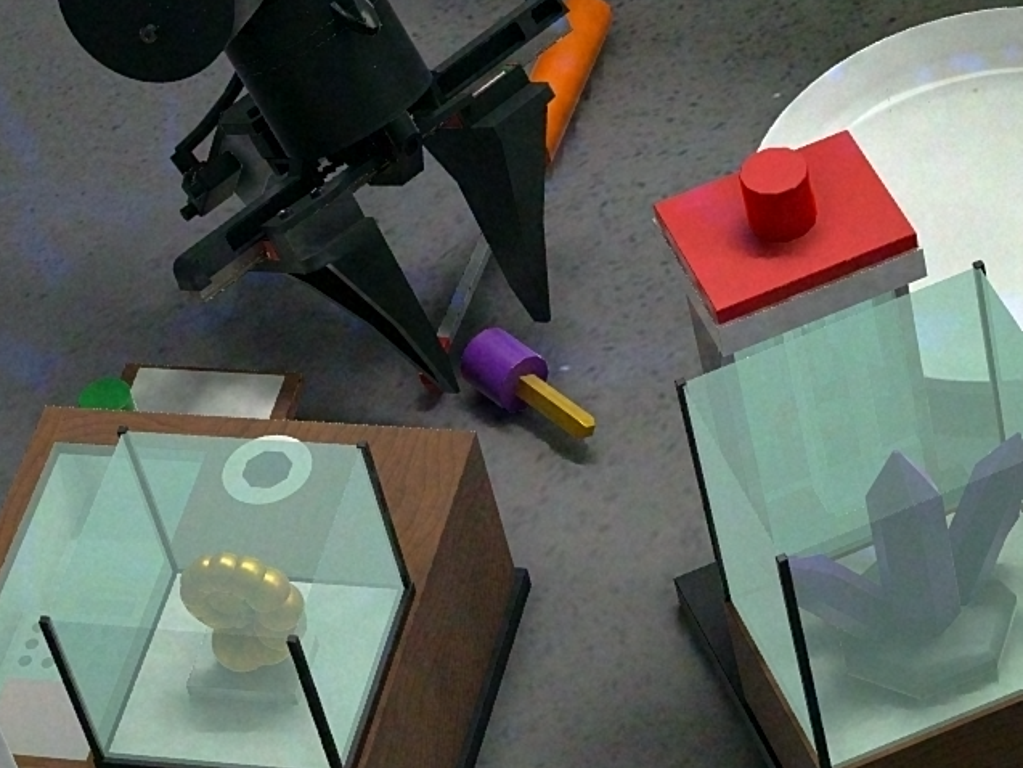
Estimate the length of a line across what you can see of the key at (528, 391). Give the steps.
Actual span ≈ 1.9 cm
Endpoints: (515, 411), (547, 365)
Apparent span = √((547 - 515)² + (411 - 365)²) = 56 px
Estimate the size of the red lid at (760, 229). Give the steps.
Actual span ≈ 6.5 cm
Endpoints: (680, 261), (882, 181)
Apparent span = √((882 - 680)² + (261 - 181)²) = 217 px
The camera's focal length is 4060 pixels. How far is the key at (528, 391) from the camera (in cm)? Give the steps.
Depth = focal length · actual span / apparent span = 4060 · 1.9 / 56 = 137.8 cm
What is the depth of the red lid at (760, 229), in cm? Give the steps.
Depth = focal length · actual span / apparent span = 4060 · 6.5 / 217 = 121.6 cm
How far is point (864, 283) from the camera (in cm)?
120.0
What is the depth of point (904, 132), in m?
1.48
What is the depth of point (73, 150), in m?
1.57
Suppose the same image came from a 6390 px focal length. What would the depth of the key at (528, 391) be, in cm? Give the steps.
Depth = focal length · actual span / apparent span = 6390 · 1.9 / 56 = 216.8 cm
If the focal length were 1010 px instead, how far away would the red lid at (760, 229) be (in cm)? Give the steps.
Depth = focal length · actual span / apparent span = 1010 · 6.5 / 217 = 30.3 cm
